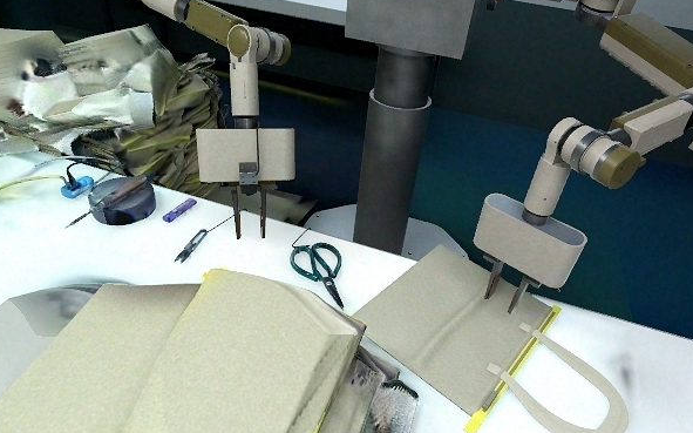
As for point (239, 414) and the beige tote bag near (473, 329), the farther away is the beige tote bag near (473, 329).
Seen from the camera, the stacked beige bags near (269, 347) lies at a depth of 54.2 cm.
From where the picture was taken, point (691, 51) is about 78.4 cm away.
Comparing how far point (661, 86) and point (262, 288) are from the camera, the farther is point (661, 86).
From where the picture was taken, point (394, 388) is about 61.9 cm away.
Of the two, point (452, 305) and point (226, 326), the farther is point (452, 305).
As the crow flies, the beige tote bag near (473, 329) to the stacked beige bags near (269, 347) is 40.1 cm.
